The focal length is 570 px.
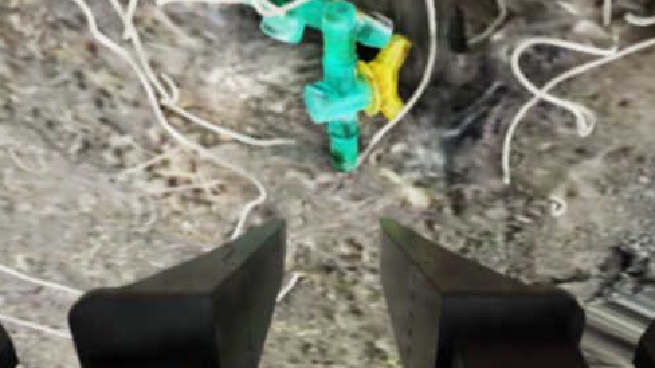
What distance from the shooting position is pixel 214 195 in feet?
1.14

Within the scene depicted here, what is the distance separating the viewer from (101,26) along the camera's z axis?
0.29 meters

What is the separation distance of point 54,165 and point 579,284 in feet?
1.06

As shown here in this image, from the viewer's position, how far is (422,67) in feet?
0.98

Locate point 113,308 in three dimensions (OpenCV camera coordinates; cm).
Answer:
(-4.1, 2.4, 11.2)

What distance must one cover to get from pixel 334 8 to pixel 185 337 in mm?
183

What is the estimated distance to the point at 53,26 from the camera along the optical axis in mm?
280

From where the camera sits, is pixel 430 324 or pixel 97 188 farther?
pixel 97 188

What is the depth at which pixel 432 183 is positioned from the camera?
1.122 ft

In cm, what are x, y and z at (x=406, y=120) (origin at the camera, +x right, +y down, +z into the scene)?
(4.5, -3.6, 32.5)

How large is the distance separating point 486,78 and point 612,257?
141mm

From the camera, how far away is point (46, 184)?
0.33m

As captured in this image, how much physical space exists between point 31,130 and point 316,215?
167 millimetres

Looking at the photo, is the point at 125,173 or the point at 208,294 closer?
the point at 208,294

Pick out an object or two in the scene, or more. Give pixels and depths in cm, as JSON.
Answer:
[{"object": "valve", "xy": [348, 90], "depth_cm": 27.7}]

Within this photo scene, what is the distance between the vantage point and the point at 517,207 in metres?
0.34

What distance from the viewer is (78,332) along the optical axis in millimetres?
115

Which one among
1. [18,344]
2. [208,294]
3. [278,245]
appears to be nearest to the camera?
[208,294]
